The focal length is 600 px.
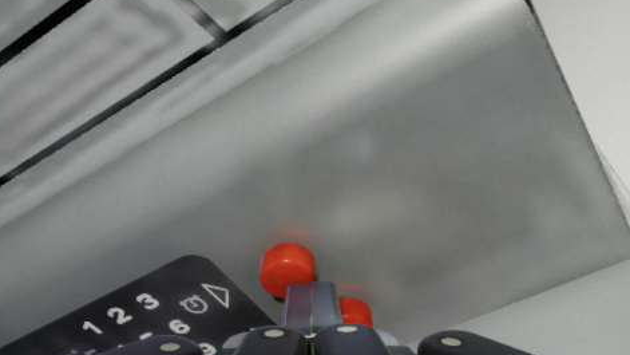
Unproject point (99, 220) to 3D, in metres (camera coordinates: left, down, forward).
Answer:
(0.056, 0.011, 0.157)

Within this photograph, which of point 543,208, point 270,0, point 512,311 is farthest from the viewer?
point 512,311

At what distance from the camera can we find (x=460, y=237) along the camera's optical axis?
15.7cm

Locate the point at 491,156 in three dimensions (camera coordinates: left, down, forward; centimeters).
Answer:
(-4.1, -0.5, 14.1)

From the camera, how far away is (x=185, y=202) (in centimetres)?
15.0

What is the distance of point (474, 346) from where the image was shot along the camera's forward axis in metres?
0.106

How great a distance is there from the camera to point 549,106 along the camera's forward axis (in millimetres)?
133

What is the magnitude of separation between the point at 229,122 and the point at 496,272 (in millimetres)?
83

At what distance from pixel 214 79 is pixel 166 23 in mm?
21

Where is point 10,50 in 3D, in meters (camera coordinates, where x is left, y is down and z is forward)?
(0.063, -0.026, 0.122)

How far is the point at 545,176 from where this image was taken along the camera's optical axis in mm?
145

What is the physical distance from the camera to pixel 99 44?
12.6 cm

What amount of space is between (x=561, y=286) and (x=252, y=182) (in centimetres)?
9.1

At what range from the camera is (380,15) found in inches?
5.22

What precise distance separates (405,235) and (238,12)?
0.230ft

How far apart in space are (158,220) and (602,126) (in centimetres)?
50.5

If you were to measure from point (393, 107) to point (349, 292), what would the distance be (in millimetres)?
60

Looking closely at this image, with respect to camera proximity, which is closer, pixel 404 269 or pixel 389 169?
pixel 389 169

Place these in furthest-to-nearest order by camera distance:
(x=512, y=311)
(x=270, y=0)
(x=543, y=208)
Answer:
1. (x=512, y=311)
2. (x=543, y=208)
3. (x=270, y=0)

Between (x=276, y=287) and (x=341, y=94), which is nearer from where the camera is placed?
(x=341, y=94)

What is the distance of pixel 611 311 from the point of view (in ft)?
0.523

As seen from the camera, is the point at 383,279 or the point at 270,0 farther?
the point at 383,279

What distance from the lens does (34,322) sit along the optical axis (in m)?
0.176
